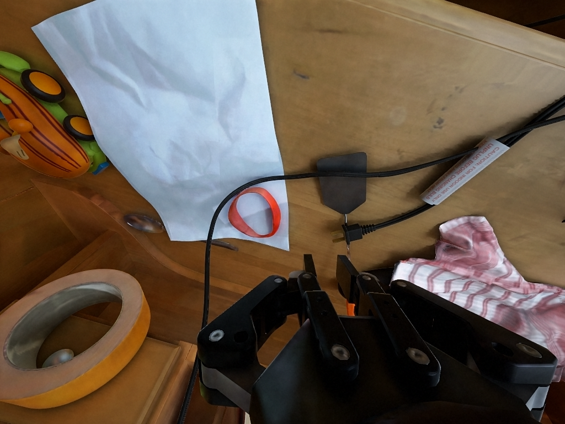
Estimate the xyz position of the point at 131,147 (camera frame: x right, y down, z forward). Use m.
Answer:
(-0.185, -0.079, 0.228)

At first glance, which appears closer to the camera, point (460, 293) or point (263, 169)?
point (263, 169)

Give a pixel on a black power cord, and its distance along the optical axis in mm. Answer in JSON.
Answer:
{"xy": [489, 148], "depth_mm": 156}

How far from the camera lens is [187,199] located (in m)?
0.272

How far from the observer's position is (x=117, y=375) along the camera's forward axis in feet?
0.659

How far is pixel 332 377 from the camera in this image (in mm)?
59

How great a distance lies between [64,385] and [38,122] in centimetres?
24.8

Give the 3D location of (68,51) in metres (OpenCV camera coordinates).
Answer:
(-0.201, -0.151, 0.175)

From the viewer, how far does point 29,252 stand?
12.39 inches

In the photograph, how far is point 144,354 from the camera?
0.218 metres

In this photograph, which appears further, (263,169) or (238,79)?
(263,169)

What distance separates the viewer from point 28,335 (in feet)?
0.622

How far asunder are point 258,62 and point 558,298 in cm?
48.5

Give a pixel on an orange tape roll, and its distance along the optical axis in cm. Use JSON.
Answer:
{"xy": [27, 385], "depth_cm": 15.2}

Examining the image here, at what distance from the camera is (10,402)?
0.151 metres

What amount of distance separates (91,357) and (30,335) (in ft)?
0.277

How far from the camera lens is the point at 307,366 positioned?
0.209ft

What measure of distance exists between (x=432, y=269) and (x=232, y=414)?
303 mm

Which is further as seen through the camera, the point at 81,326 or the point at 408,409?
the point at 81,326
